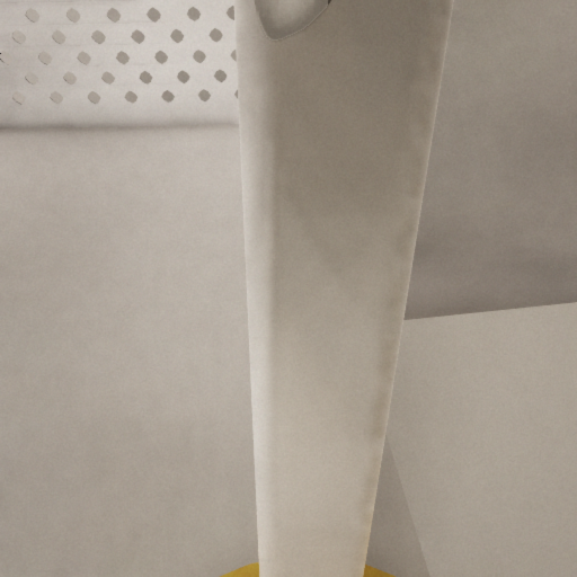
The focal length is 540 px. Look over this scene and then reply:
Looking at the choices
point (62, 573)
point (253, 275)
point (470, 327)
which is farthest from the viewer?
point (470, 327)

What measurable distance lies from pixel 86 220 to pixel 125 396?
12.9cm

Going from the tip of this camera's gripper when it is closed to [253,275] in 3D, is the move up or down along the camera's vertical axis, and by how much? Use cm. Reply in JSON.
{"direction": "up", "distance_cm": 4.8}

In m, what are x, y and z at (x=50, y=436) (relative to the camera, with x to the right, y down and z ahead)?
(-0.067, 0.042, 0.151)

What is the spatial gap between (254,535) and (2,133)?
13.95 inches

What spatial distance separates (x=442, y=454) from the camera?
0.435 metres

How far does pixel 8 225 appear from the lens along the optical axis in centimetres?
25.8

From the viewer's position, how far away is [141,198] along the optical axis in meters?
0.285

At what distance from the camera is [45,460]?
0.144m

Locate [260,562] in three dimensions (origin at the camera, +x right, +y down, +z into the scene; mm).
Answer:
(-2, 17, 34)

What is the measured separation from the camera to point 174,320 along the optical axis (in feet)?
0.644

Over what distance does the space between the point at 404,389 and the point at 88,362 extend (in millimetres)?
366

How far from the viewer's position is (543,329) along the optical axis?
52.9 centimetres

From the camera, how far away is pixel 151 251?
0.238 meters

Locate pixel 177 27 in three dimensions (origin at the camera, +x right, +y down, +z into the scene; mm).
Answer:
(-73, -173, 354)

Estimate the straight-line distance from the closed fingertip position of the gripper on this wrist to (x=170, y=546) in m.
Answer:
0.051

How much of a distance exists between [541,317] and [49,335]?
1.611 ft

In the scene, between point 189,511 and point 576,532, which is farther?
point 576,532

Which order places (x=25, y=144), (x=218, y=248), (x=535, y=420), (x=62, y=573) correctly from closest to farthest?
1. (x=62, y=573)
2. (x=218, y=248)
3. (x=25, y=144)
4. (x=535, y=420)

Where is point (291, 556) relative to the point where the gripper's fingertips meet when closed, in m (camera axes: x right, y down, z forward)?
(-0.002, -0.031, -0.052)

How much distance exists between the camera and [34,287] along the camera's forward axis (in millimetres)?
214

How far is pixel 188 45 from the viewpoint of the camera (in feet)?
1.185

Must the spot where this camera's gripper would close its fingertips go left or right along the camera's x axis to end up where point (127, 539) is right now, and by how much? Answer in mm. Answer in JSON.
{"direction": "left", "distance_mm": 40}

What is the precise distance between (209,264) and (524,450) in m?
0.330

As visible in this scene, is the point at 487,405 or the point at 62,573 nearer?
the point at 62,573

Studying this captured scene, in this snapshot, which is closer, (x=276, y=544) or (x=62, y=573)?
(x=276, y=544)
